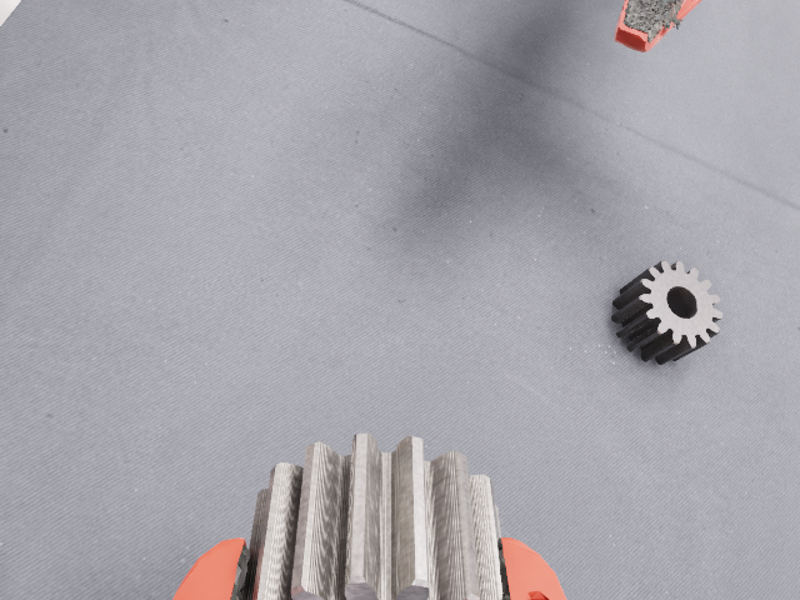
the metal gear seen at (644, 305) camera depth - 34.0 centimetres
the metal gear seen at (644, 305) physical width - 4.5 centimetres
